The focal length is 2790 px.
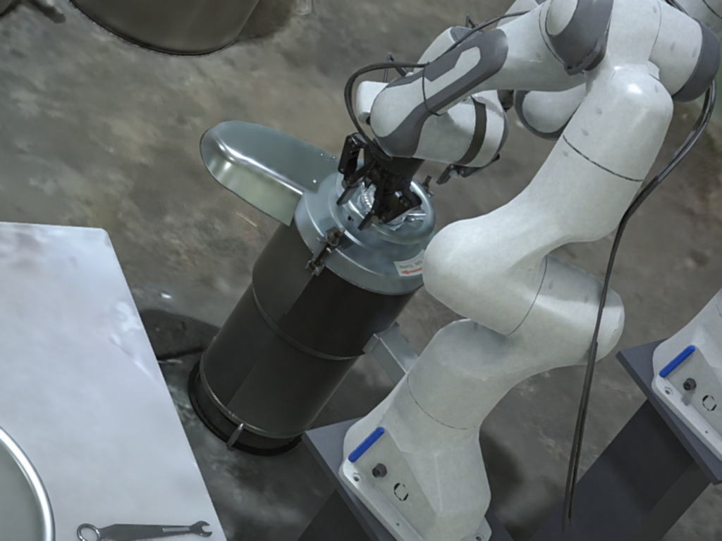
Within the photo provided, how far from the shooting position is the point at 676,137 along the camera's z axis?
5.287 metres

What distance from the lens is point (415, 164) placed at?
12.256ft

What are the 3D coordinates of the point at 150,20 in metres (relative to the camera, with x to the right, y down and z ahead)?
(-0.351, -0.417, 4.646)

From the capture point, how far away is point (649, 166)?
10.612 feet

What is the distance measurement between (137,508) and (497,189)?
1747 millimetres

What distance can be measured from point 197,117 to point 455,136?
114.5 centimetres

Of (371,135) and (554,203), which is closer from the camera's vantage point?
(554,203)

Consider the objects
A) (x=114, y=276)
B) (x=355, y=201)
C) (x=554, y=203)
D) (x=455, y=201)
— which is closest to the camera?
(x=554, y=203)

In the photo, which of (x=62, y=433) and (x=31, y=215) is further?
(x=31, y=215)

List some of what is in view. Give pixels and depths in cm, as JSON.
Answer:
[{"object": "metal wrench", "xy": [166, 531], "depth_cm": 327.0}]

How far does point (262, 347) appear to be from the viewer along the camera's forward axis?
158.47 inches

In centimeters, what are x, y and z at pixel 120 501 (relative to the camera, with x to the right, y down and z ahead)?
(-28.3, 27.2, 327.3)

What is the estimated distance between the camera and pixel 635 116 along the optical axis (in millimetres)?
3187

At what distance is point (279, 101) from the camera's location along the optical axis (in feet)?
15.652

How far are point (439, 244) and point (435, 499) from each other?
1.115ft

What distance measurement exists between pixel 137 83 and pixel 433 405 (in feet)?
4.608

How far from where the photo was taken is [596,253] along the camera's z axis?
491.0 centimetres

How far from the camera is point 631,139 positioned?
10.475ft
